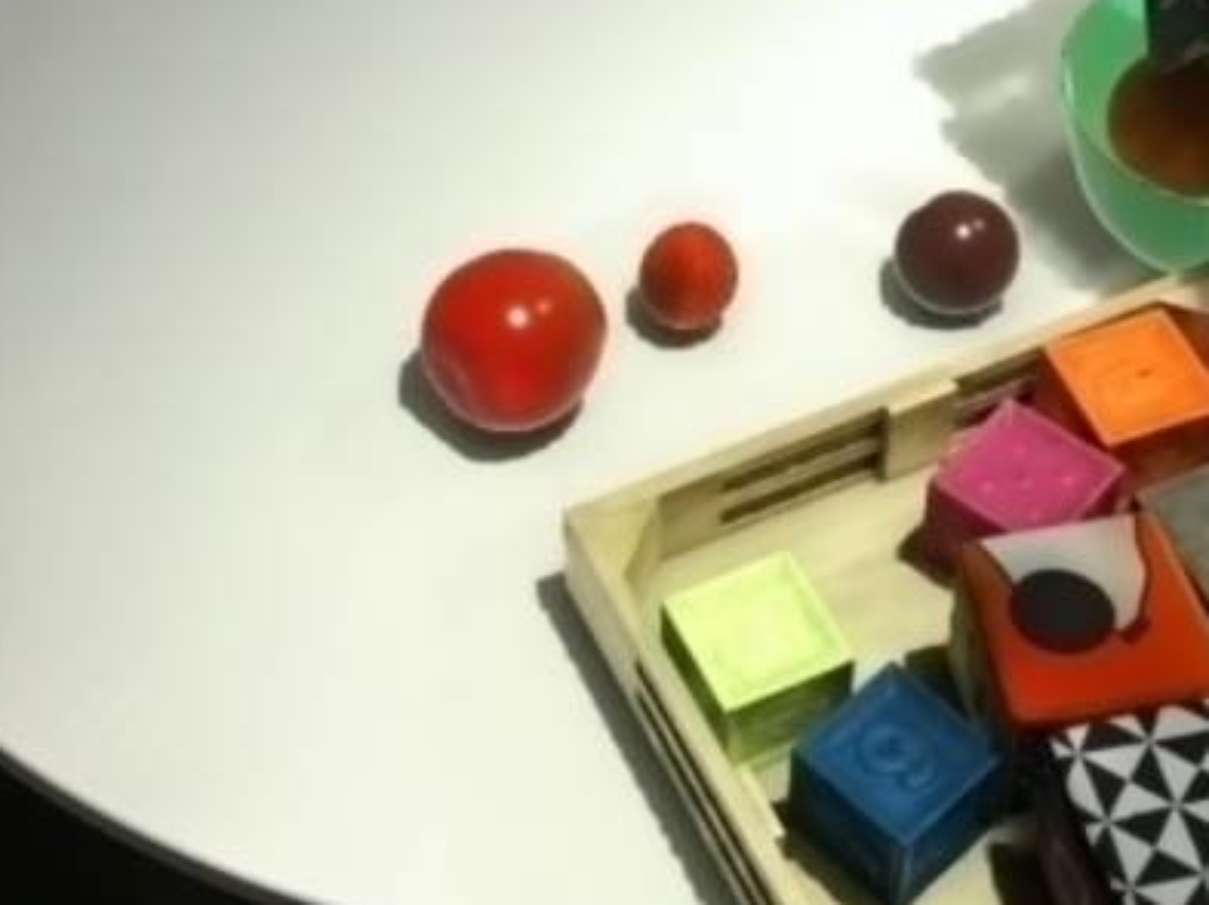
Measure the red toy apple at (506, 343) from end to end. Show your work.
Real size ~ 7.8 cm
Endpoints: (447, 403), (579, 271)
Apparent size = sqrt((579 - 447)**2 + (403 - 271)**2) = 187 px
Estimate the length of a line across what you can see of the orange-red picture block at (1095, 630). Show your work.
Real size ~ 9.5 cm
Endpoints: (961, 695), (1192, 584)
Apparent size = sqrt((1192 - 961)**2 + (695 - 584)**2) = 256 px
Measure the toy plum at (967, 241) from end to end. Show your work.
Real size ~ 5.2 cm
Endpoints: (913, 296), (1000, 209)
Apparent size = sqrt((1000 - 913)**2 + (296 - 209)**2) = 123 px
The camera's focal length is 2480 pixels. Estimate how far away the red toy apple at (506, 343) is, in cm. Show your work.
Depth = focal length * real size / apparent size = 2480 * 7.8 / 187 = 103.4 cm
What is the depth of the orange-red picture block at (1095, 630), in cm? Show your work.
Depth = focal length * real size / apparent size = 2480 * 9.5 / 256 = 92.0 cm
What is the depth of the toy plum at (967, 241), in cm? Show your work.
Depth = focal length * real size / apparent size = 2480 * 5.2 / 123 = 104.8 cm
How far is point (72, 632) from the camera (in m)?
1.007
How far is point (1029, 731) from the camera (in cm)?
85.4
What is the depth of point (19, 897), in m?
1.746
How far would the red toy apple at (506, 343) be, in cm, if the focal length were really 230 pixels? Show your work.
Depth = focal length * real size / apparent size = 230 * 7.8 / 187 = 9.6 cm
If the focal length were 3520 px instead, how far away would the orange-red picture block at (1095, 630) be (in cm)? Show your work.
Depth = focal length * real size / apparent size = 3520 * 9.5 / 256 = 130.6 cm
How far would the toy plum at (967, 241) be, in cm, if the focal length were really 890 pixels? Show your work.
Depth = focal length * real size / apparent size = 890 * 5.2 / 123 = 37.6 cm
